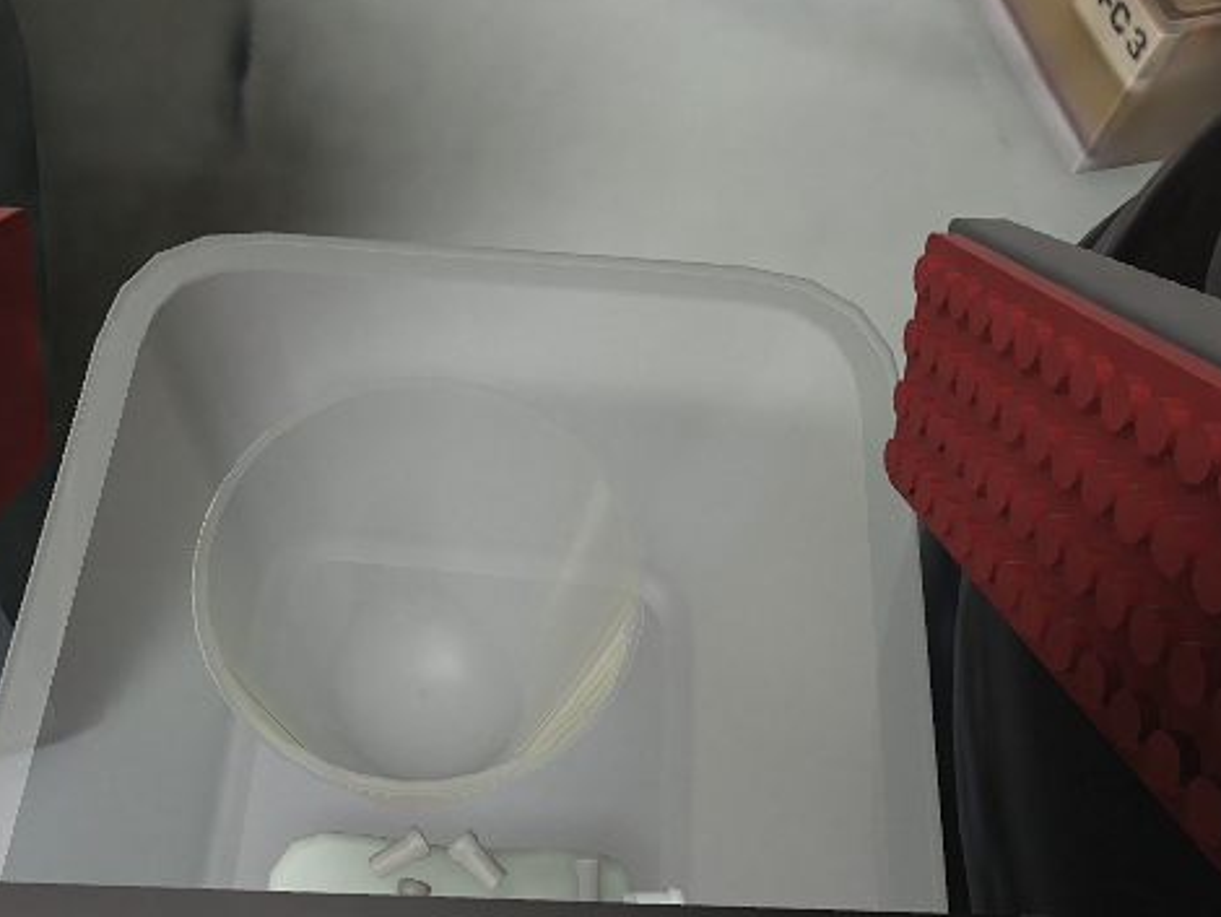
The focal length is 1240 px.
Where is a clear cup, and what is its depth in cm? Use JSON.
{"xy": [502, 635], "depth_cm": 24.0}
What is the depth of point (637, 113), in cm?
30.9
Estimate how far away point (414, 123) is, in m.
0.308
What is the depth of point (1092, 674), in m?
0.070
